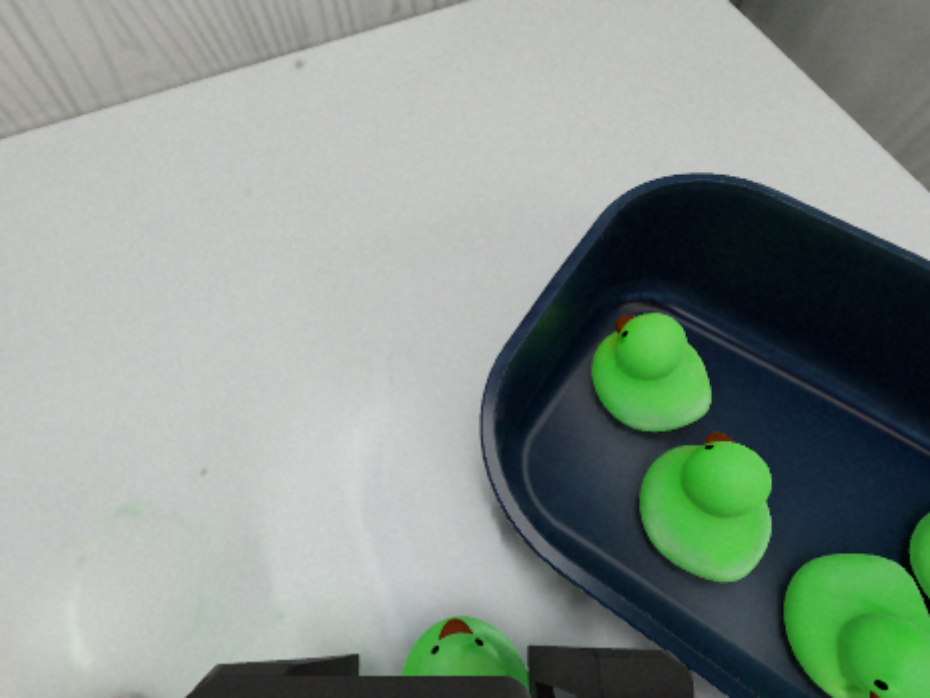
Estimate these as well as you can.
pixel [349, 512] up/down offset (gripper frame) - up 4.9 cm
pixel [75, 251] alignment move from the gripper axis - left 19.8 cm, then up 17.9 cm
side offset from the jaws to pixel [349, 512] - left 4.0 cm
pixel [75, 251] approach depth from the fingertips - 6.5 cm
